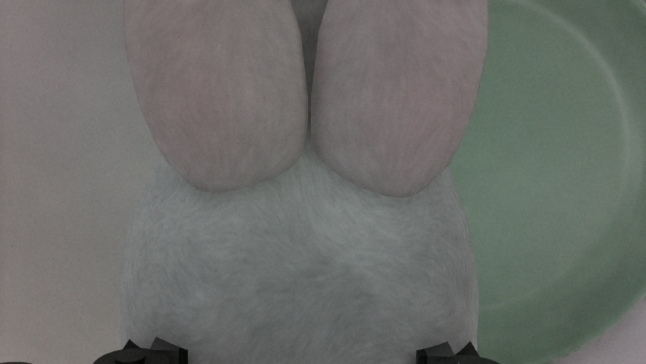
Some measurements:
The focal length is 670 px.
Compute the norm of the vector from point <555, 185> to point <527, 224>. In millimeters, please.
Looks like 23 millimeters.
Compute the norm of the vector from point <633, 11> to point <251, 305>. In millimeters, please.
Looks like 243 millimeters.
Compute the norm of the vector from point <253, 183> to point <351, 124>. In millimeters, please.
Looks like 20 millimeters.
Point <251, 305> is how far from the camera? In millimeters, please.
The camera is 111 millimeters from point <251, 305>.
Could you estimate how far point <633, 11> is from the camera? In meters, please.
Estimated at 0.283 meters.
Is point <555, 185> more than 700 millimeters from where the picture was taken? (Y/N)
N
